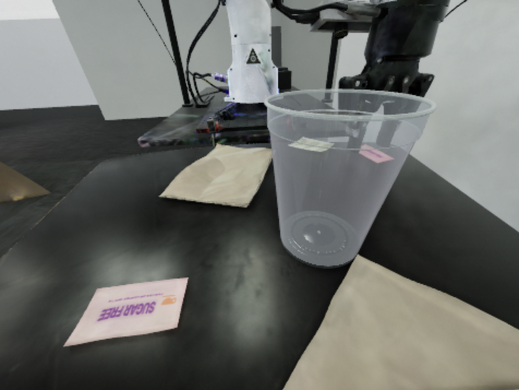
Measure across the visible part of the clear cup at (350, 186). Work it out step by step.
True size ~ 13.0 cm
Endpoints: (350, 89), (350, 261)
Size in pixels = 261 - 89 = 172 px
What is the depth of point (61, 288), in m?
0.148
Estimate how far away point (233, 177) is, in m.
0.274
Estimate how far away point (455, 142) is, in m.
0.899
